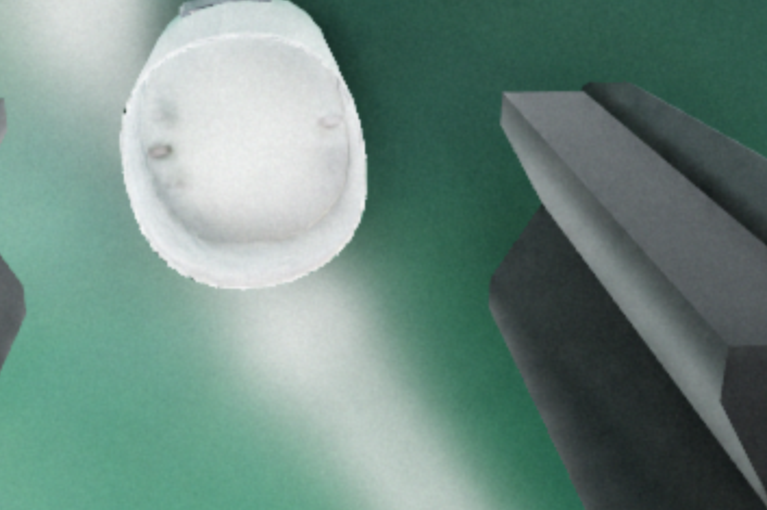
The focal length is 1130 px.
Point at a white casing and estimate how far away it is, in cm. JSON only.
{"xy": [287, 159], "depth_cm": 14.1}
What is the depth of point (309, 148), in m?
0.140
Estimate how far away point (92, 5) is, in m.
0.156
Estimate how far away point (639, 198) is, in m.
0.076
